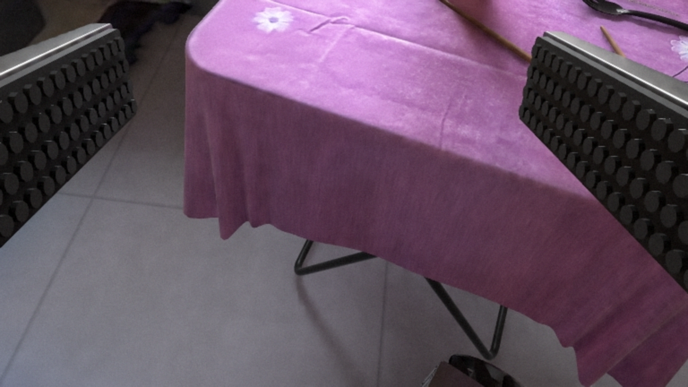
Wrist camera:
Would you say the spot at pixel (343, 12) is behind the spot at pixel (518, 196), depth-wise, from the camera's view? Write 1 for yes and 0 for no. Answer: 1
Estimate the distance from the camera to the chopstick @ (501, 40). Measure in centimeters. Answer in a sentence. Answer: From the look of it, the chopstick @ (501, 40) is 53 centimeters from the camera.
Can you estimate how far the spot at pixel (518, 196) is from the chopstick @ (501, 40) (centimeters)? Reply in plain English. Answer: Straight-line distance, the chopstick @ (501, 40) to the spot at pixel (518, 196): 19 centimeters.
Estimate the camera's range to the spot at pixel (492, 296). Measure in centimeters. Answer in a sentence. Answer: The spot at pixel (492, 296) is at a depth of 58 centimeters.
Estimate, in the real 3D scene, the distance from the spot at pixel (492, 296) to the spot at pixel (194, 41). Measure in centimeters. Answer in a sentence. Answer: In the real scene, the spot at pixel (492, 296) and the spot at pixel (194, 41) are separated by 46 centimeters, point to point.
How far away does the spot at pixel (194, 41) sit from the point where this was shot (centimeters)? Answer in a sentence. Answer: The spot at pixel (194, 41) lies at roughly 51 centimeters from the camera.
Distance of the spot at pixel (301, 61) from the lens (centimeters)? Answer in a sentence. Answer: The range from the camera to the spot at pixel (301, 61) is 50 centimeters.
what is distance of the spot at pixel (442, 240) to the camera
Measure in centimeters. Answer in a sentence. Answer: The distance between the lens and the spot at pixel (442, 240) is 53 centimeters.
